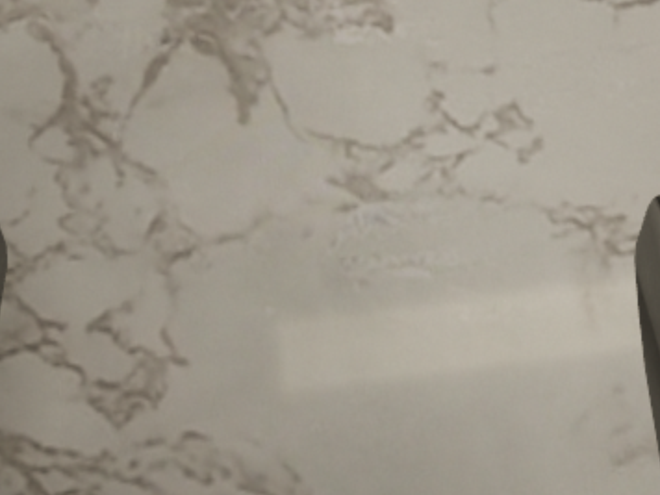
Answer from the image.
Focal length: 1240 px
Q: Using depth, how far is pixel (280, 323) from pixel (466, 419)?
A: 0.04 meters.
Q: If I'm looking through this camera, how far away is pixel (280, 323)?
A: 0.23 meters.
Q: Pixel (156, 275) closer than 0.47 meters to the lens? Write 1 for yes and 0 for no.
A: 1
